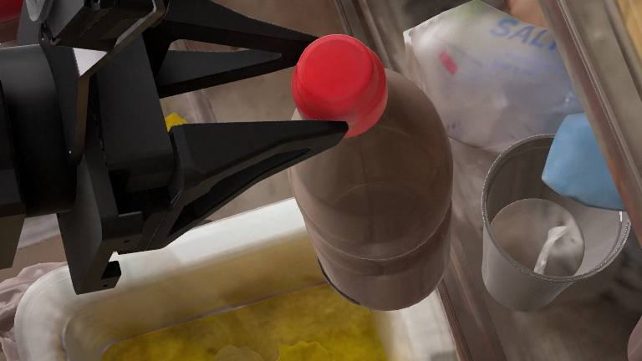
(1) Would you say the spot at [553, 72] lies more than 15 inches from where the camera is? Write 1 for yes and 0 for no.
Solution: 1
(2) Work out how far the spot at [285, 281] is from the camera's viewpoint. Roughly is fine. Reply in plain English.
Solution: About 33 inches.
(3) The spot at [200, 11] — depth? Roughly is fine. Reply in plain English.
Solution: Estimated at 17 inches.
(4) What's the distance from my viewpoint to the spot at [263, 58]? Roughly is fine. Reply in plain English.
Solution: About 18 inches from the camera.
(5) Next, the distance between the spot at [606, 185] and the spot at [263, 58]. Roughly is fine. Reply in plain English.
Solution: roughly 13 inches
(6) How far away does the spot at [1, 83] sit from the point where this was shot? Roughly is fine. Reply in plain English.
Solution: It's 15 inches away.
